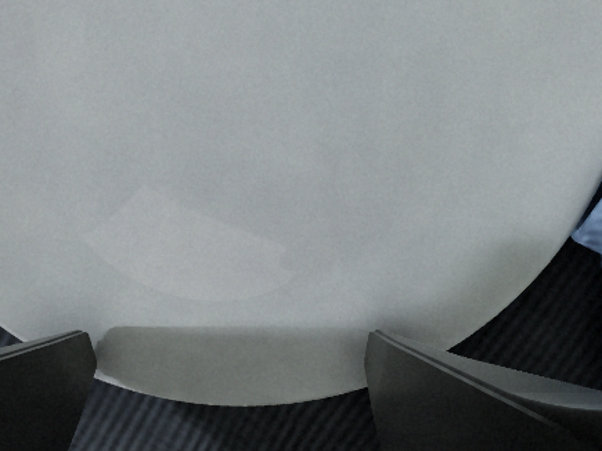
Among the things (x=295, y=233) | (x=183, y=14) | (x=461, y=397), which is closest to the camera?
(x=461, y=397)

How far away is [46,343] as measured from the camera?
9.3cm

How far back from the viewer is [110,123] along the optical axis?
97 millimetres

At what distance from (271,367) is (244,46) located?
0.243 feet

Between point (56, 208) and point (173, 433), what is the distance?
0.06m

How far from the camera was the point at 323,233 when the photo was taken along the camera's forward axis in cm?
11.2

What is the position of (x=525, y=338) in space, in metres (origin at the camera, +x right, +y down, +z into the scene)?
(0.053, 0.027, 0.129)

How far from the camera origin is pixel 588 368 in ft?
0.43

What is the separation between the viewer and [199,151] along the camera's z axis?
0.329 feet

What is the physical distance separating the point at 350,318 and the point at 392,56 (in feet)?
0.19

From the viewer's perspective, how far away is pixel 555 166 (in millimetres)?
103

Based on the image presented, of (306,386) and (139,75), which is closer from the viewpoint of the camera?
(139,75)

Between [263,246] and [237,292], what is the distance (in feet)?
0.04

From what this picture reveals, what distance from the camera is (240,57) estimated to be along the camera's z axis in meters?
0.09

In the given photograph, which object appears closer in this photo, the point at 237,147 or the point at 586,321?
the point at 237,147

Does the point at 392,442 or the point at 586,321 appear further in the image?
the point at 586,321

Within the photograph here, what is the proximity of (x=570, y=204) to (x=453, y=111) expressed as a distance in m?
0.03

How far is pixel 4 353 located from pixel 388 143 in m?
0.08

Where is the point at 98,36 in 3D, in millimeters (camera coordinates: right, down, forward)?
(-35, -33, 89)

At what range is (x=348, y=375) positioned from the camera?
0.13 m

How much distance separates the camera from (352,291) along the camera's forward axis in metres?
0.12

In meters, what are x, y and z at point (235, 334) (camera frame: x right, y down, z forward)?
(-0.015, 0.026, 0.123)

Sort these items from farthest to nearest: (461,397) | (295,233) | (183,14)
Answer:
(295,233) > (183,14) > (461,397)
